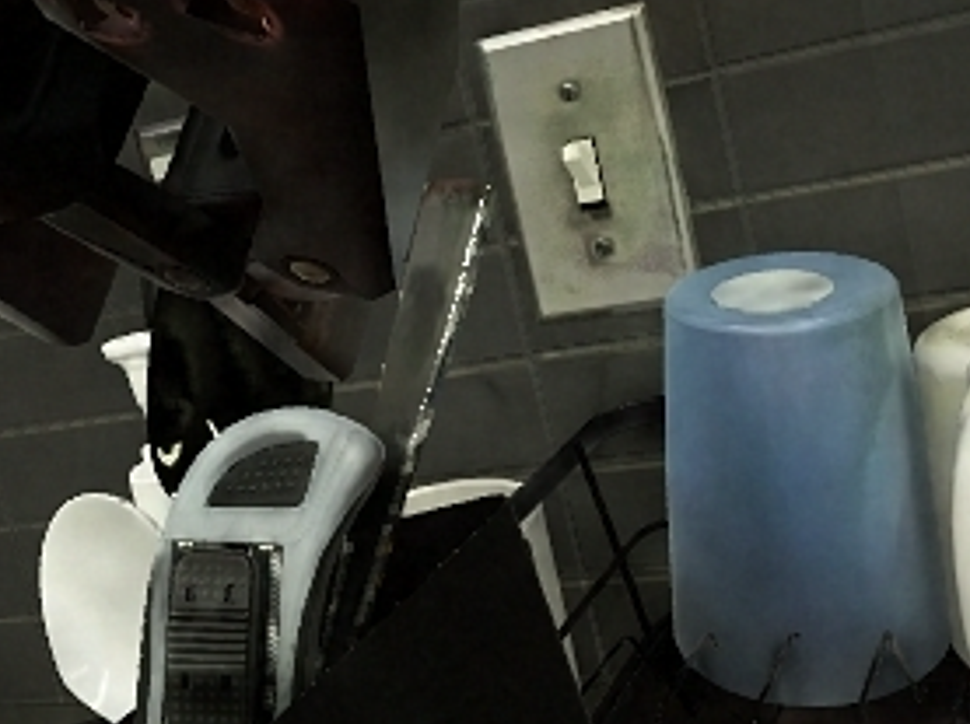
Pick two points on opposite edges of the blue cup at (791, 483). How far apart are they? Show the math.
Actual size ≈ 13.8 cm
Edges: (762, 255), (821, 705)
Size in the image = √((821 − 762)² + (705 − 255)²) = 454 px
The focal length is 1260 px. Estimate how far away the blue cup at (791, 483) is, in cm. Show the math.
Distance from the camera = focal length × actual size ÷ size in the image = 1260 × 13.8 ÷ 454 = 38.3 cm
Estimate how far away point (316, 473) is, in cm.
23.9
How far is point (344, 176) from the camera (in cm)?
9.6
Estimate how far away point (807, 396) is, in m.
0.358
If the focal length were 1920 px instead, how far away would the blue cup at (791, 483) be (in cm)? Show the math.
Distance from the camera = focal length × actual size ÷ size in the image = 1920 × 13.8 ÷ 454 = 58.4 cm
